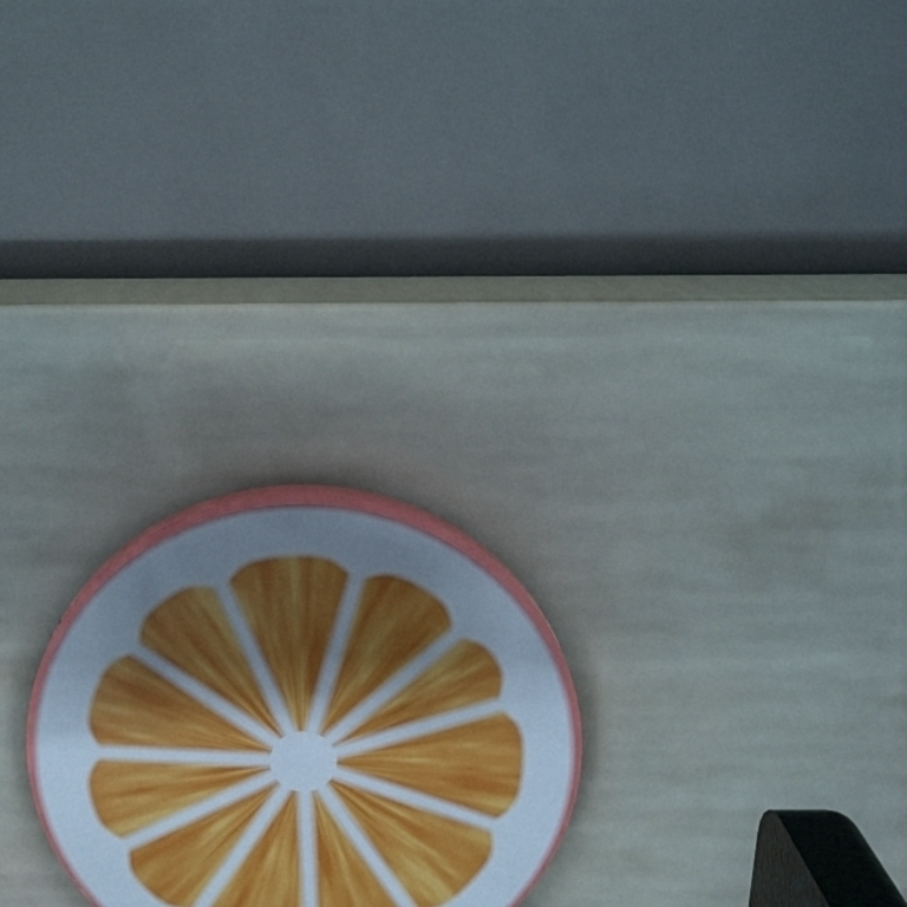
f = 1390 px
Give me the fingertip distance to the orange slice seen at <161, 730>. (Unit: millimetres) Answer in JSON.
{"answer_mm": 28}

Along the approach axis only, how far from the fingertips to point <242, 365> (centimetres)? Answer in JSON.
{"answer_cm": 3.1}

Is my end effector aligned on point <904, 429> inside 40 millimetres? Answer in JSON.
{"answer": false}

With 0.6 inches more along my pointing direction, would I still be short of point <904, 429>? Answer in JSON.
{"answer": true}

